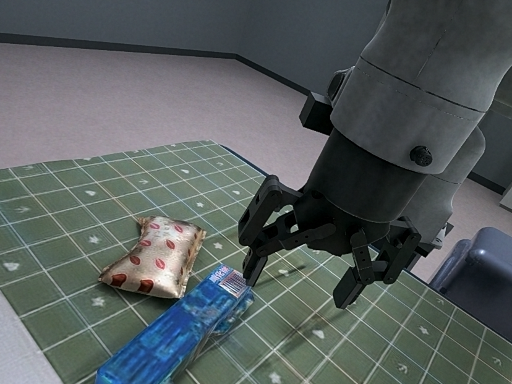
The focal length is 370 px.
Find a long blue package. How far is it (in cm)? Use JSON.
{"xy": [159, 355], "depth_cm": 35.1}
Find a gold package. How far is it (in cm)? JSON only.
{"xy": [160, 249], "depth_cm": 49.0}
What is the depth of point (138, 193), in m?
0.628
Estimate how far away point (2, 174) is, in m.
0.563
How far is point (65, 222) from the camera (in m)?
0.518
